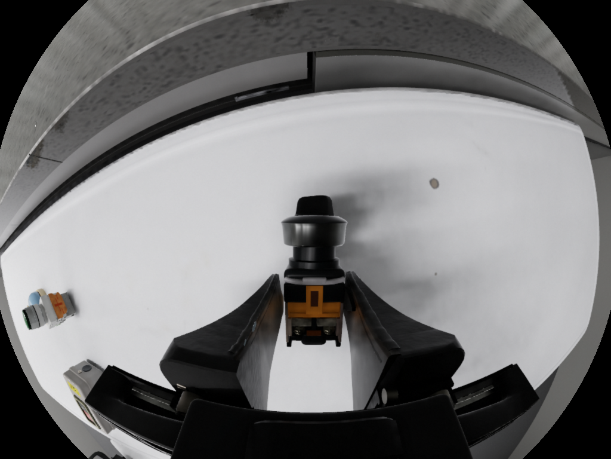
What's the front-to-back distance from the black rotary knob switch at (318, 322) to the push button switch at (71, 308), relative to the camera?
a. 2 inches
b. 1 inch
a
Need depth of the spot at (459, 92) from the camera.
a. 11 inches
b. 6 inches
b
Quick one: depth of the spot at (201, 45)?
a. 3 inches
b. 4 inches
a
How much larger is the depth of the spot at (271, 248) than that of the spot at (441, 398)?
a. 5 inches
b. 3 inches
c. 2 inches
a
